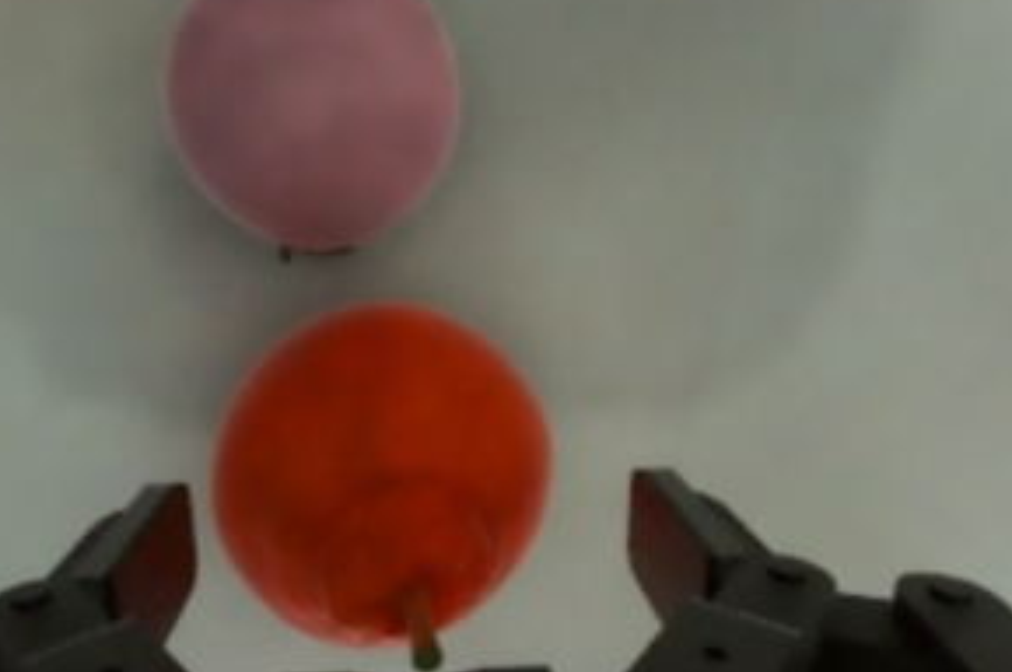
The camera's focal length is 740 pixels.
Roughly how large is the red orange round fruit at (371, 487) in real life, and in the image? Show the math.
Physical size ≈ 7.8 cm
Edges: (283, 619), (476, 330)
Size in the image = √((476 - 283)² + (619 - 330)²) = 348 px
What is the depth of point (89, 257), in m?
0.202
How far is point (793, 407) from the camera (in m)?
0.219
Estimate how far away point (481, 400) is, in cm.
16.2
